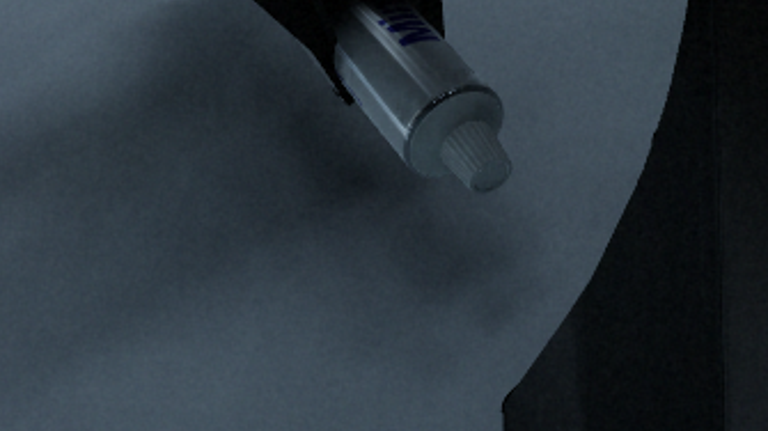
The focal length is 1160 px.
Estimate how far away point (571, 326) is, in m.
0.222
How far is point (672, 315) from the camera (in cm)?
18.7
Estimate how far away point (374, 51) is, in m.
0.359
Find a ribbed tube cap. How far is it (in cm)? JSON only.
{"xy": [473, 140], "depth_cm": 33.5}
